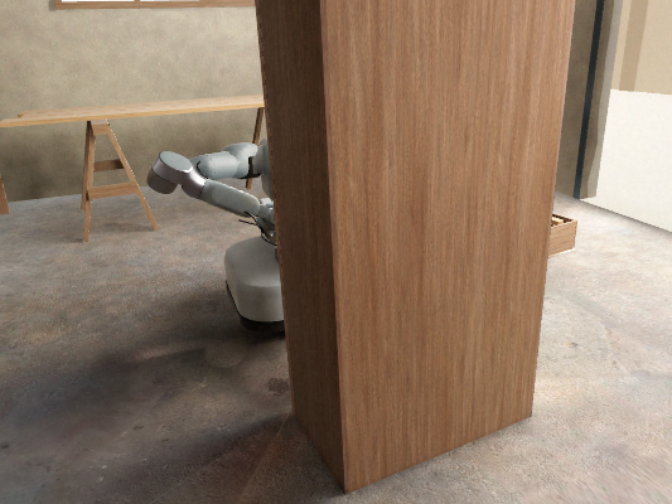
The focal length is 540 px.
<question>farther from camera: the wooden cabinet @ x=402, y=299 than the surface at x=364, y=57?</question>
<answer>yes</answer>
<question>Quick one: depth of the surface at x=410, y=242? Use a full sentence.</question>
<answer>The camera depth at the surface at x=410, y=242 is 1.3 m.</answer>
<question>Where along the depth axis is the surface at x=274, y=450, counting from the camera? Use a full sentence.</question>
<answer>Measured from the camera, the surface at x=274, y=450 is 1.6 m away.</answer>
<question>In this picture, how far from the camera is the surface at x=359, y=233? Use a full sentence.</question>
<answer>In camera coordinates, the surface at x=359, y=233 has a depth of 1.2 m.</answer>
